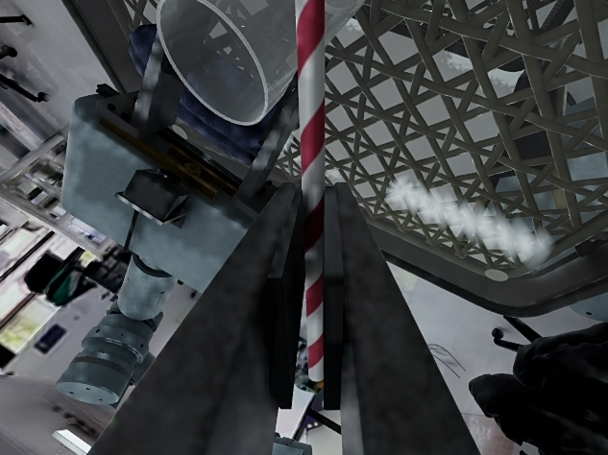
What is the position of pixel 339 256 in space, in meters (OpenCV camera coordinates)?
(0.006, 0.005, 0.048)

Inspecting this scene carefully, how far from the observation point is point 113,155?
0.199 meters

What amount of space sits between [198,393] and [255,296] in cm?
1.4

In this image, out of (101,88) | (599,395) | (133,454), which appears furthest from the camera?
(599,395)

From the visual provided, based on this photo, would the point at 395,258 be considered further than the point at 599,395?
No

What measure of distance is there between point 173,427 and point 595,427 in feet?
4.976

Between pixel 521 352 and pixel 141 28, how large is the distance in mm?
1336

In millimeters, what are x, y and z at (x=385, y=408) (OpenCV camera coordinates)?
(6, 14, 22)

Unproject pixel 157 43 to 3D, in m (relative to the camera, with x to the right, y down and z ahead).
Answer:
(-0.072, -0.090, 0.163)

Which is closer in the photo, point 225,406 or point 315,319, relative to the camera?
point 225,406

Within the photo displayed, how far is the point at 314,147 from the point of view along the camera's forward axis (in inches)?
3.12

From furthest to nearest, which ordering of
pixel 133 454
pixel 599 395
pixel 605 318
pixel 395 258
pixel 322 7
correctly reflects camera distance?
1. pixel 599 395
2. pixel 605 318
3. pixel 395 258
4. pixel 322 7
5. pixel 133 454

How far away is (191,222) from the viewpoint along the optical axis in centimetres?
21.1

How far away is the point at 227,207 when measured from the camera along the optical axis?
0.206 metres

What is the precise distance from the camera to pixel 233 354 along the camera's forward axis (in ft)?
0.095

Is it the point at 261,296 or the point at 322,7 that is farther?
the point at 322,7

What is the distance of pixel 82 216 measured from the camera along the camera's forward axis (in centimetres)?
23.6

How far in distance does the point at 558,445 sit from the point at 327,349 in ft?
5.353

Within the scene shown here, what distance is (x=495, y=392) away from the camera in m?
1.249

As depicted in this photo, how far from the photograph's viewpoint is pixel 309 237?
0.089m

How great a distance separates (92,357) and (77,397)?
46 millimetres

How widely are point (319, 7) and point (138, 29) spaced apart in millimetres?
325

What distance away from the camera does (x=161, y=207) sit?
0.170 meters
